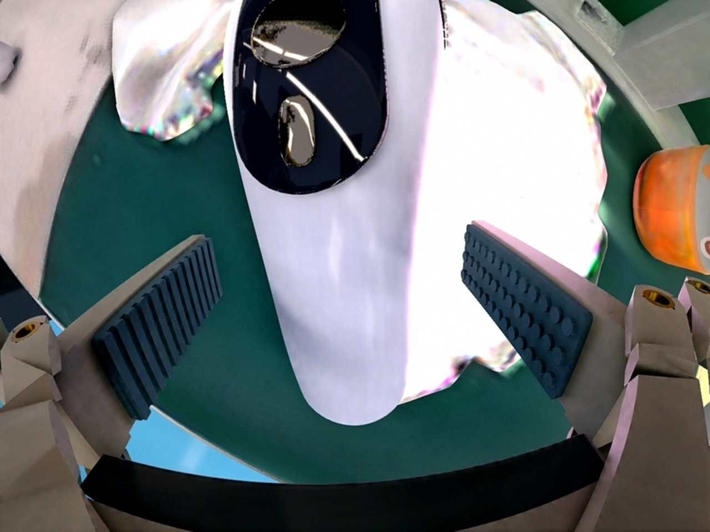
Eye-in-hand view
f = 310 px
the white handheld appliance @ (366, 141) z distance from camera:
64mm.
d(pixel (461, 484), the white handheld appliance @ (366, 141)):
63mm.
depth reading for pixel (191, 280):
72mm.
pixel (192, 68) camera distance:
105mm.
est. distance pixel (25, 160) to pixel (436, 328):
268mm.
